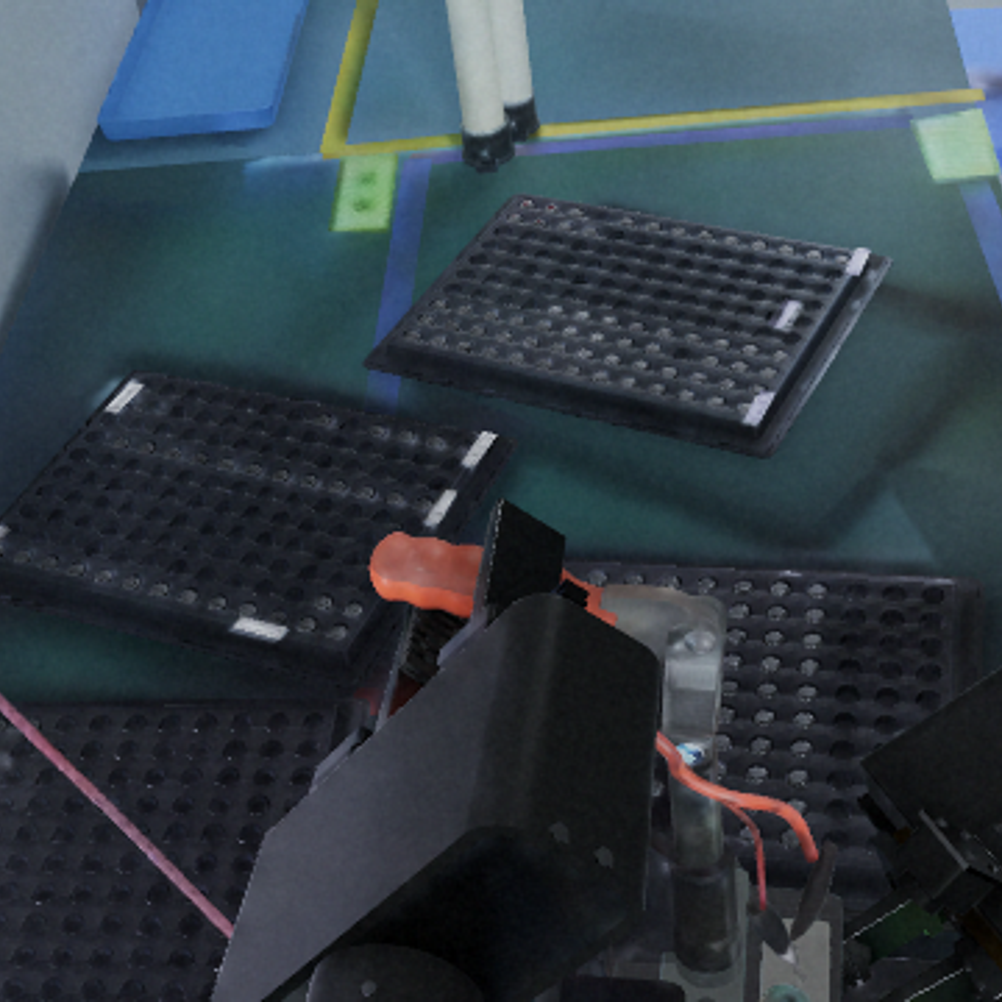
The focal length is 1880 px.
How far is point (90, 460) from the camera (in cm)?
117.4
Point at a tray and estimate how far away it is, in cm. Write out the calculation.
Pixel: (616, 299)
Endpoints: (445, 270), (834, 358)
Size in pixels = √((834 - 445)² + (358 - 270)²) = 399 px
Real size ≈ 27.3 cm
Distance from the camera = focal length · real size / size in pixels = 1880 · 27.3 / 399 = 128.6 cm
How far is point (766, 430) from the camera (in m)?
1.12
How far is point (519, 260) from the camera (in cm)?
127.3
